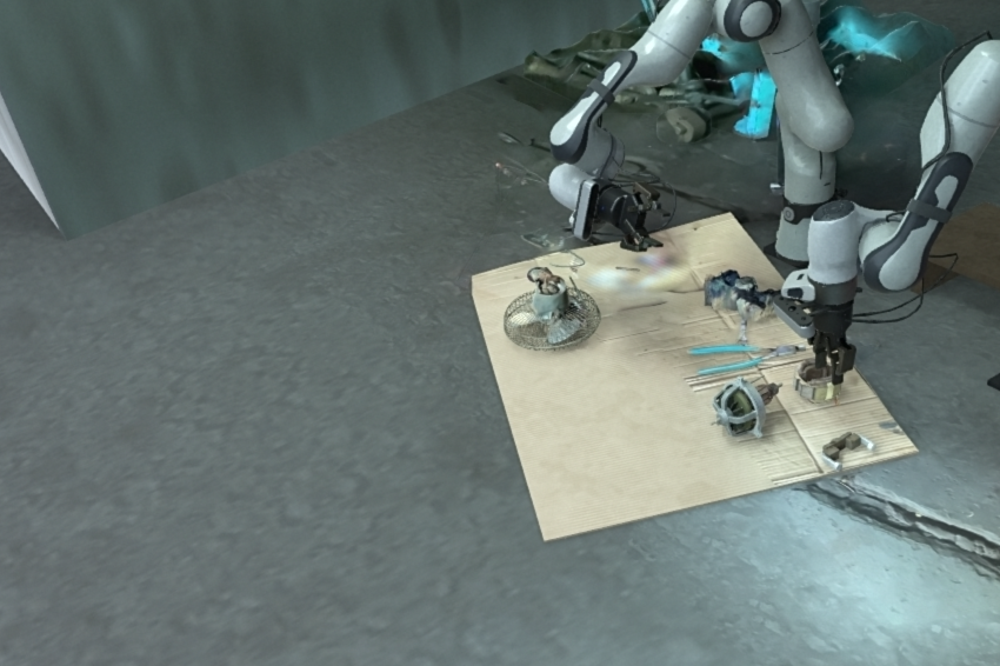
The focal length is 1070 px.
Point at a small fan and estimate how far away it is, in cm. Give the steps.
Location: (554, 308)
Opposite edges: (534, 348), (573, 281)
Size in pixels = sqrt((573 - 534)^2 + (348 - 281)^2) = 78 px
True size: about 18.2 cm
Distance from the camera = focal length * true size / size in pixels = 1070 * 18.2 / 78 = 249.7 cm
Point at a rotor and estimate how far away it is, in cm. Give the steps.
Location: (745, 399)
Opposite edges: (730, 435), (752, 380)
Size in pixels = sqrt((752 - 730)^2 + (435 - 380)^2) = 59 px
True size: about 11.5 cm
Distance from the camera = focal length * true size / size in pixels = 1070 * 11.5 / 59 = 208.6 cm
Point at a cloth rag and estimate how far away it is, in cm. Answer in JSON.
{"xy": [740, 298], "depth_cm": 243.4}
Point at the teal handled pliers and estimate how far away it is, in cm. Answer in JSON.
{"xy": [773, 351], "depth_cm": 232.5}
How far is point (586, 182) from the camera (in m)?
2.21
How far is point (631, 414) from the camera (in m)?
2.25
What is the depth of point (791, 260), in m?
2.57
